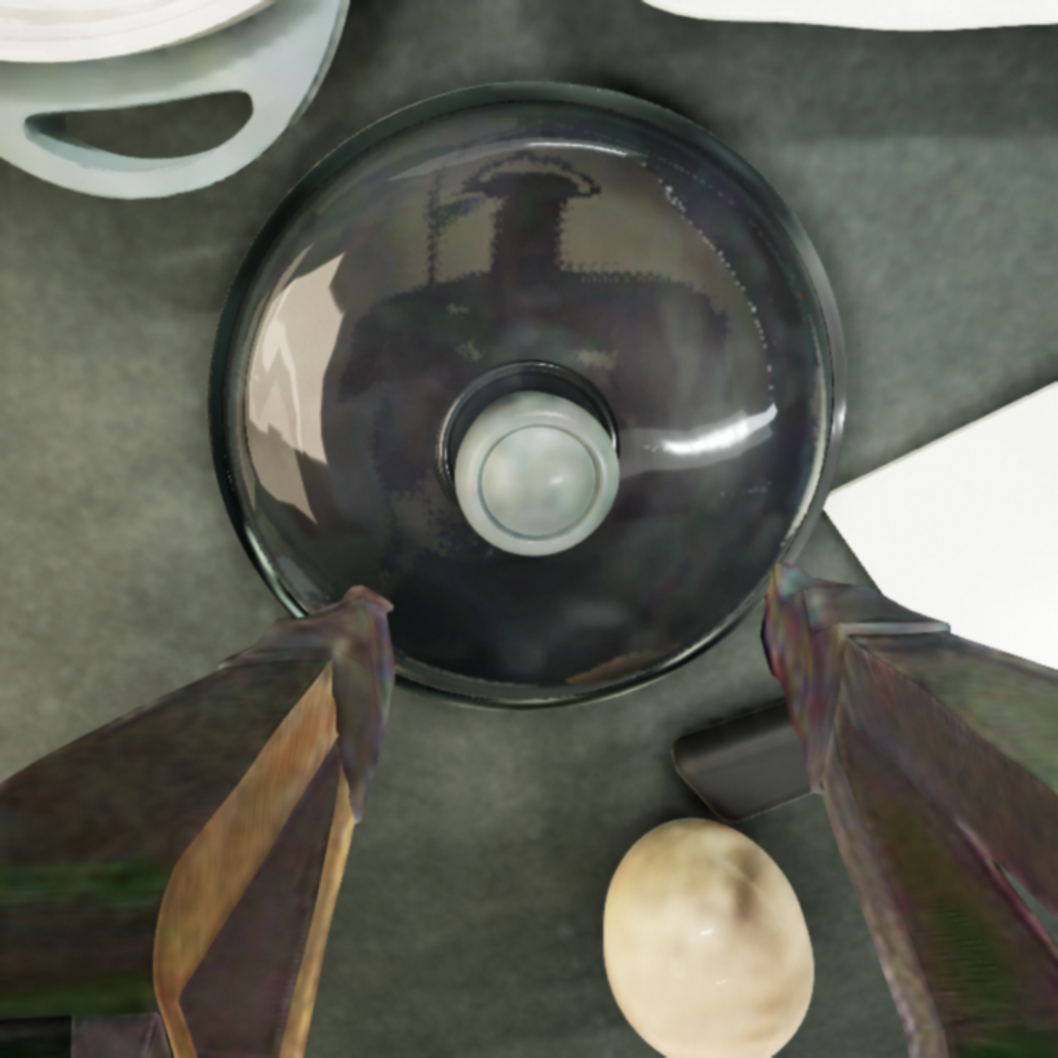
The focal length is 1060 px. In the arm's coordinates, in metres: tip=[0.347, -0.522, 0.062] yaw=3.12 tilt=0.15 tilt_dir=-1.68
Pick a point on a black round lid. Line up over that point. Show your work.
Black round lid: at (514, 368)
Going straight down, the gripper lands at: (566, 515)
Offset right in the picture ≈ -0.008 m
Offset up in the picture ≈ 0.021 m
Picture right, in the arm's axes = (cos(yaw), sin(yaw)) = (cos(3.12), sin(3.12)) = (-1.000, 0.022)
Picture up, in the arm's axes = (-sin(yaw), cos(yaw)) = (-0.022, -1.000)
Move = offset right * picture right + offset up * picture up = -0.008 * (-1.000, 0.022) + 0.021 * (-0.022, -1.000) = (0.008, -0.021) m
New position = tip + move = (0.347, -0.522) + (0.008, -0.021) = (0.355, -0.543) m
Distance to move = sqrt(0.008^2 + (-0.021)^2) = 0.022 m
Already lined up (within 0.02 m)? 0.022 >= 0.02, so no
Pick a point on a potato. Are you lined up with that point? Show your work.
Potato: at (708, 929)
Going straight down, the gripper lands at: (566, 515)
Offset right in the picture ≈ 0.027 m
Offset up in the picture ≈ -0.084 m
Picture right, in the arm's axes = (cos(yaw), sin(yaw)) = (cos(3.12), sin(3.12)) = (-1.000, 0.022)
Picture up, in the arm's axes = (-sin(yaw), cos(yaw)) = (-0.022, -1.000)
Move = offset right * picture right + offset up * picture up = 0.027 * (-1.000, 0.022) + (-0.084) * (-0.022, -1.000) = (-0.025, 0.085) m
New position = tip + move = (0.347, -0.522) + (-0.025, 0.085) = (0.322, -0.437) m
Distance to move = sqrt((-0.025)^2 + 0.085^2) = 0.089 m
Lined up (within 0.02 m)? 0.089 >= 0.02, so no
